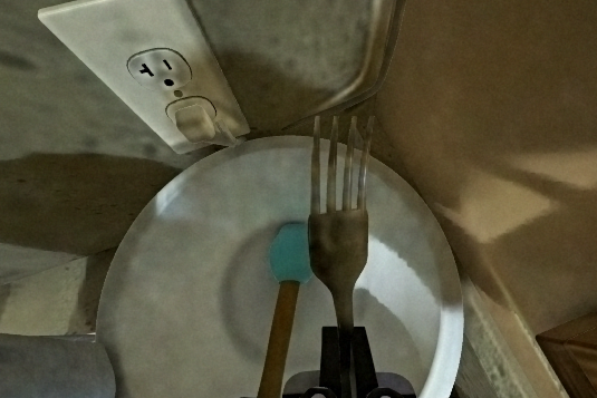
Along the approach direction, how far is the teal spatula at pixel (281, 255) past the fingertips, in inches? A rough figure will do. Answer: 7in or so.
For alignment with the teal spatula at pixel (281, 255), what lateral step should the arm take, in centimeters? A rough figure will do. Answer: Probably 6cm to the left.
